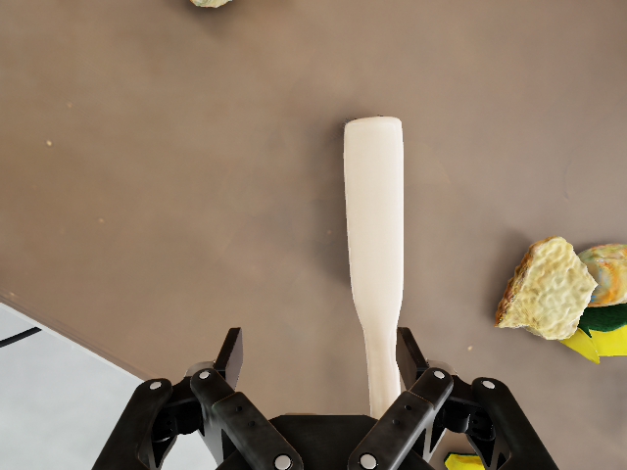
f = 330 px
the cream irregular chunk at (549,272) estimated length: 0.08 meters.
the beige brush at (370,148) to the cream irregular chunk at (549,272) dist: 0.17 meters.
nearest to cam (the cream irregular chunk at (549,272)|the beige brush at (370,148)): The beige brush.
